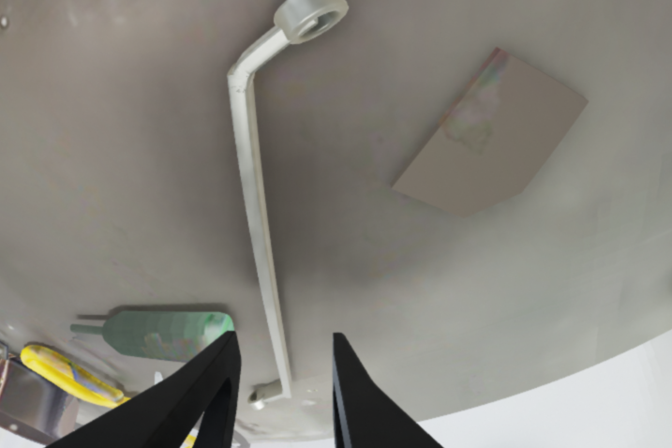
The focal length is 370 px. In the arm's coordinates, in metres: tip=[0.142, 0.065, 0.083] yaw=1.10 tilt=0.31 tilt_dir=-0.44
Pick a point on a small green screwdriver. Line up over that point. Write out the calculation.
Small green screwdriver: pixel (138, 338)
Where the gripper would land: (289, 283)
Offset right in the image ≈ -0.063 m
Offset up in the image ≈ -0.017 m
Image right, in the arm's axes = (cos(yaw), sin(yaw)) = (cos(1.10), sin(1.10)) = (0.454, 0.891)
Image up, in the arm's axes = (-sin(yaw), cos(yaw)) = (-0.891, 0.454)
Move = offset right · image right + offset up · image up = -0.063 · (0.454, 0.891) + (-0.017) · (-0.891, 0.454) = (-0.013, -0.064) m
Target = tip + move = (0.142, 0.065) + (-0.013, -0.064) = (0.129, 0.001) m
Length of the move = √((-0.013)² + (-0.064)²) = 0.065 m
Already lined up (within 0.02 m)? 0.065 ≥ 0.02, so no
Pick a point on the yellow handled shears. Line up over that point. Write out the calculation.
Yellow handled shears: pixel (109, 396)
Where the gripper would land: (289, 283)
Offset right in the image ≈ -0.125 m
Offset up in the image ≈ -0.102 m
Image right, in the arm's axes = (cos(yaw), sin(yaw)) = (cos(1.10), sin(1.10)) = (0.454, 0.891)
Image up, in the arm's axes = (-sin(yaw), cos(yaw)) = (-0.891, 0.454)
Move = offset right · image right + offset up · image up = -0.125 · (0.454, 0.891) + (-0.102) · (-0.891, 0.454) = (0.034, -0.158) m
Target = tip + move = (0.142, 0.065) + (0.034, -0.158) = (0.176, -0.093) m
Length of the move = √(0.034² + (-0.158)²) = 0.162 m
Already lined up (within 0.02 m)? 0.162 ≥ 0.02, so no
